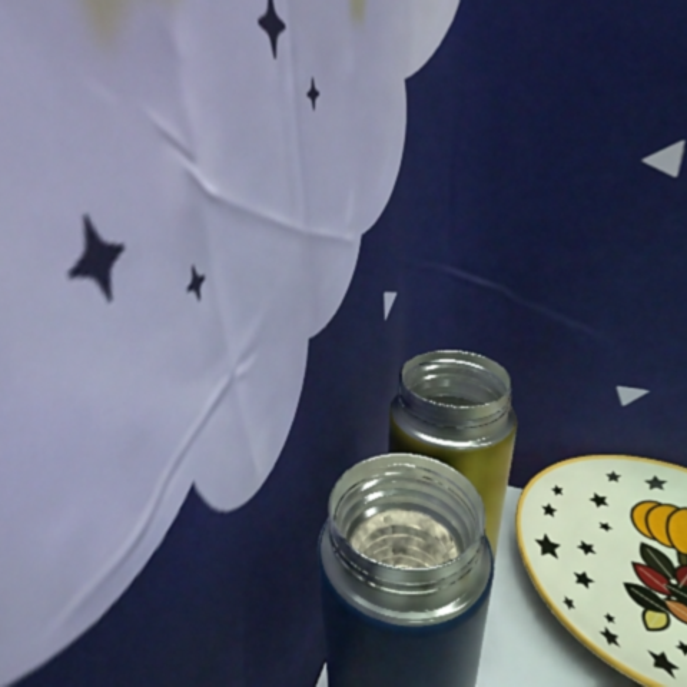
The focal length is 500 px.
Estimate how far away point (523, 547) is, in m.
0.378
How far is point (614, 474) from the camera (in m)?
0.456
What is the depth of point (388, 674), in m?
0.171
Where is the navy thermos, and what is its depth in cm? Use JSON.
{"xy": [395, 631], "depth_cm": 15.9}
